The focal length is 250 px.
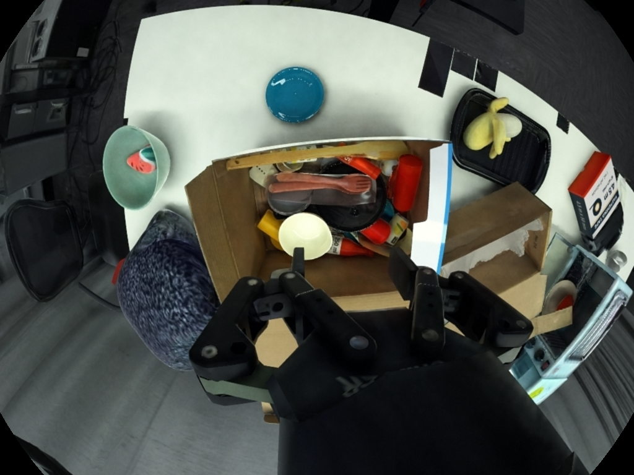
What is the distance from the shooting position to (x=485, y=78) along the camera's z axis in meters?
0.322

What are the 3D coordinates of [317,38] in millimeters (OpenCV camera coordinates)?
(1, -341, 332)

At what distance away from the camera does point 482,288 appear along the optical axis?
10.7 cm

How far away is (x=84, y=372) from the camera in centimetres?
59.9

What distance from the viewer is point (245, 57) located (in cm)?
35.2

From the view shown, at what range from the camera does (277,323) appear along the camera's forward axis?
1.104 feet

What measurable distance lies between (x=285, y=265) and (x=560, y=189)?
2.132ft

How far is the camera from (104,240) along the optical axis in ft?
3.039

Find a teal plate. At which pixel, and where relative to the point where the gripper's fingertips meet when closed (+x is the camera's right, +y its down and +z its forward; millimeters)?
(289,89), offset (-67, -265, 196)

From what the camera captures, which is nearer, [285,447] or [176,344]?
[285,447]

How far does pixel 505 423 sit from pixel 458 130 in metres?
0.447

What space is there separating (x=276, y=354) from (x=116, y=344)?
1021 millimetres

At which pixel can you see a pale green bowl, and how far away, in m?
[146, 187], 0.447 m

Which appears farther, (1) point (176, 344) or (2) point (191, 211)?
(1) point (176, 344)

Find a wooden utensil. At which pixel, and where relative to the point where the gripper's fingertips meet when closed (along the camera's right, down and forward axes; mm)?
[380, 151], offset (77, -145, 186)

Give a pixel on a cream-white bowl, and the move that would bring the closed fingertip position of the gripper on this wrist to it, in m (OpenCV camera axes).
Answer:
(310, 234), offset (-0.032, -0.019, 0.244)

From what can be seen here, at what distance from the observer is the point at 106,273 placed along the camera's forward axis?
109.5cm

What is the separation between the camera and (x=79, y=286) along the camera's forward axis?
2.696 feet

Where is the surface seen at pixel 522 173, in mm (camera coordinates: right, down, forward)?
(428, -133, 383)

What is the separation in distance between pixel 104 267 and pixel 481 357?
5.685 ft
